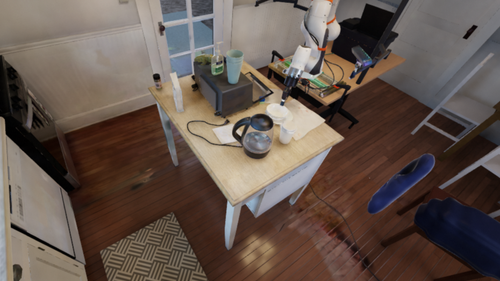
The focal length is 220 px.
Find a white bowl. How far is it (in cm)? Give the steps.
Position in the image: (281, 112)
Endpoints: (267, 110), (288, 110)
Apparent span = 288 − 267 = 21 px
True span ≈ 13.1 cm
Depth = focal length × true span / apparent span = 220 × 13.1 / 21 = 137.2 cm
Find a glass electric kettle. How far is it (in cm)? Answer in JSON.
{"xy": [259, 137], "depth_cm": 104.4}
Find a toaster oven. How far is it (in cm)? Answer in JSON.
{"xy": [230, 96], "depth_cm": 123.8}
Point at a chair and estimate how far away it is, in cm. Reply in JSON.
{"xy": [442, 222], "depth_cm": 128.5}
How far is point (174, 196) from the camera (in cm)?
199.0
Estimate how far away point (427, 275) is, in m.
1.669
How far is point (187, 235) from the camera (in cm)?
177.4
